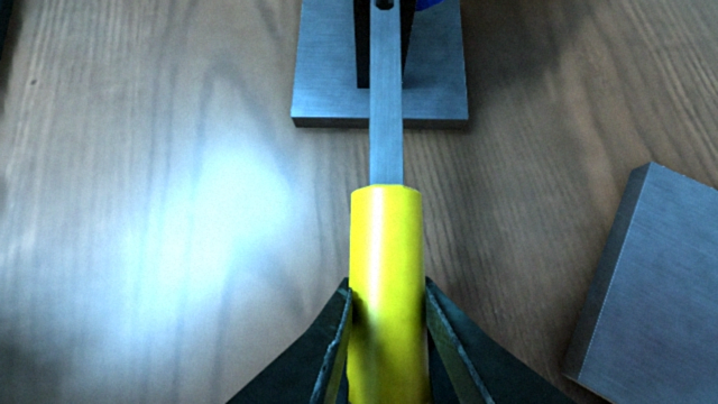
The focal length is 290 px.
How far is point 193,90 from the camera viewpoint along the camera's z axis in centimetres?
20.5

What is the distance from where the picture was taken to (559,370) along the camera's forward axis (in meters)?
0.153

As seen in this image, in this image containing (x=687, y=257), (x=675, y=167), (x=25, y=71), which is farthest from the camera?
(x=25, y=71)

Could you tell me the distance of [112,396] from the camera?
15.4cm

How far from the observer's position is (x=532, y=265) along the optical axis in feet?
0.549

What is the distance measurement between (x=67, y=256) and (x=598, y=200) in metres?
0.322

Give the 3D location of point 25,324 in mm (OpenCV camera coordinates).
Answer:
(-189, 70, 165)

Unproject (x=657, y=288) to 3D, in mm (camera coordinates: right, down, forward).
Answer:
(152, 44, 148)

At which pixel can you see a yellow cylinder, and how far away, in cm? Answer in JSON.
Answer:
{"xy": [378, 318], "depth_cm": 7.6}

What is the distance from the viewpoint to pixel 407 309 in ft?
0.253

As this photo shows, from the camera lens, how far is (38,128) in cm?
20.0

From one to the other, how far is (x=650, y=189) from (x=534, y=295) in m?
0.088

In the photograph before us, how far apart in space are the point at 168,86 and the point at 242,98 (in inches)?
2.16

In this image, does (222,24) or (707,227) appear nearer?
(707,227)

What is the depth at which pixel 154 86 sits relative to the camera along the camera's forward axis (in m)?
0.206

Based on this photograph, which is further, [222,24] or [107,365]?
[222,24]

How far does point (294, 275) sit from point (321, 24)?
16.8cm

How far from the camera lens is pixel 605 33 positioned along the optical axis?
0.210 m
